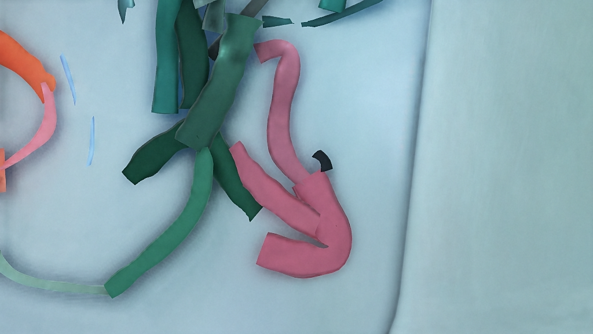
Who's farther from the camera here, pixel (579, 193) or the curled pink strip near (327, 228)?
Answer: The curled pink strip near (327, 228).
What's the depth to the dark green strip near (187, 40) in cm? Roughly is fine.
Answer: 27 cm.
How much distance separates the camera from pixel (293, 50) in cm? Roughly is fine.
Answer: 27 cm.
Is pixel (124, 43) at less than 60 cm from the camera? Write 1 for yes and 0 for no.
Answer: 1
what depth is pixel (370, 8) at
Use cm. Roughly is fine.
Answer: 28 cm.
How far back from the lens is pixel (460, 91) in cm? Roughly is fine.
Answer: 21 cm.
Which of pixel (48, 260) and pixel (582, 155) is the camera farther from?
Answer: Pixel (48, 260).
